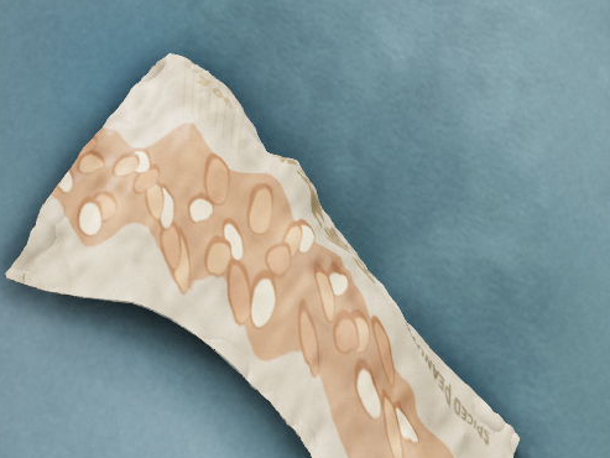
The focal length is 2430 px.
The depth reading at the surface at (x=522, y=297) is 0.82 m.
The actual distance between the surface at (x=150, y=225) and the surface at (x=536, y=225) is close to 0.14 m.
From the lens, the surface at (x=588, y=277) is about 0.83 m away.
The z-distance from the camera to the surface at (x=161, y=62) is 0.81 m.
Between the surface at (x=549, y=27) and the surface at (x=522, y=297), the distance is 0.11 m.
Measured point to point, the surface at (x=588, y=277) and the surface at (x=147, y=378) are 0.16 m apart.
